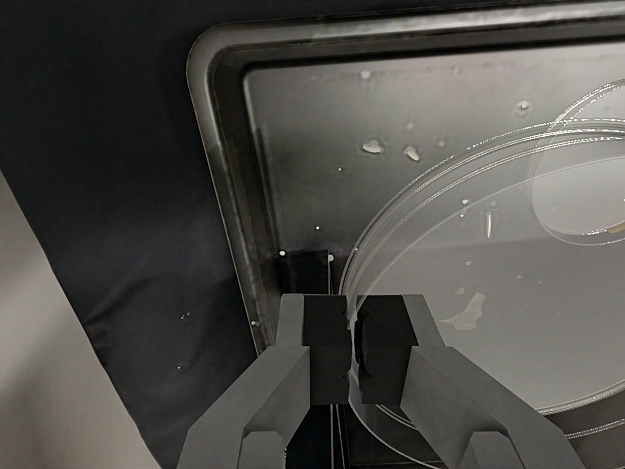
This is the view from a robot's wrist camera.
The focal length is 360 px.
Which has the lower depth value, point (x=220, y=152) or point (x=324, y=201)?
point (x=220, y=152)
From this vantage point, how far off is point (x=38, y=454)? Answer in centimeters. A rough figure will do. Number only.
22
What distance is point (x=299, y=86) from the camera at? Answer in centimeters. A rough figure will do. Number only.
18
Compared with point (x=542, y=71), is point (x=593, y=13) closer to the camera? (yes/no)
Yes.
